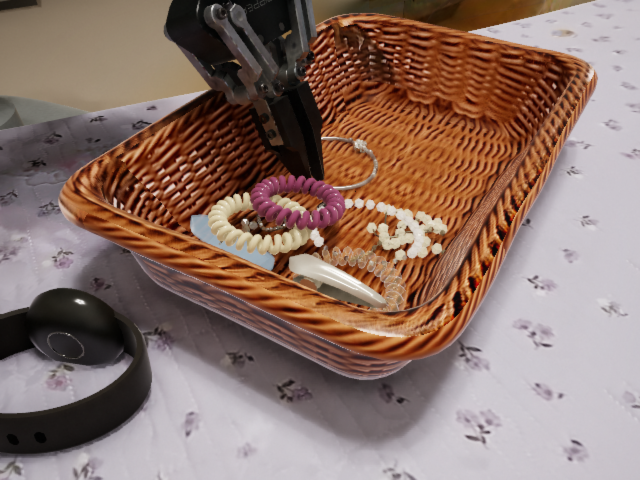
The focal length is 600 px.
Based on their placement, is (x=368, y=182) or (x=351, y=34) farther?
(x=351, y=34)

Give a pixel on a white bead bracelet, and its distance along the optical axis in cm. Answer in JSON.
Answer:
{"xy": [409, 220], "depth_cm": 32.0}

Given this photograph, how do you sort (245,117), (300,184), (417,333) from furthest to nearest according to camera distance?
(245,117), (300,184), (417,333)

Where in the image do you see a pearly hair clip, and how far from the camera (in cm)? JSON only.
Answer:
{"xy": [329, 274], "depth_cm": 27.4}

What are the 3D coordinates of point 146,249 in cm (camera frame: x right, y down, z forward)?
(-7.2, 0.4, 24.6)

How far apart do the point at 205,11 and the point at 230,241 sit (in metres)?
0.11

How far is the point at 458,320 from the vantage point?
215mm

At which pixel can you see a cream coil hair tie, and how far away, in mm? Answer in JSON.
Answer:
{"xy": [226, 210], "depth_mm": 318}

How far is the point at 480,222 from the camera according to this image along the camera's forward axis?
28.3 cm

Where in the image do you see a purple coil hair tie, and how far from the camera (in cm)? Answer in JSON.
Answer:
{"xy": [263, 190], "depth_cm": 31.7}

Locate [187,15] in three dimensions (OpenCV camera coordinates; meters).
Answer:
(-0.063, -0.107, 0.285)

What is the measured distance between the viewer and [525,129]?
0.41 m

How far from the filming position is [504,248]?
0.25 m

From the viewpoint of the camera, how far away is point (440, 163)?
1.284 ft

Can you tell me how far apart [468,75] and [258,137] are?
16.2cm

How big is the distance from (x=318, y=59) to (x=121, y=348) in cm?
25.0

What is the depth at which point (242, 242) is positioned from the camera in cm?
29.4

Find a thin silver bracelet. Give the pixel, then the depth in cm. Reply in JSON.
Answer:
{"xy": [358, 144], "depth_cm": 40.2}

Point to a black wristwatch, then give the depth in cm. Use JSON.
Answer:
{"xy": [66, 325], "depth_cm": 25.1}

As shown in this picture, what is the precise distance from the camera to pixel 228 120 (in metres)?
0.35

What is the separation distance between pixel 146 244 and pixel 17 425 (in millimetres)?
81

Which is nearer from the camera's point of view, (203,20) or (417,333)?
(417,333)

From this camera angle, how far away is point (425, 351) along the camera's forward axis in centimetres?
20.7
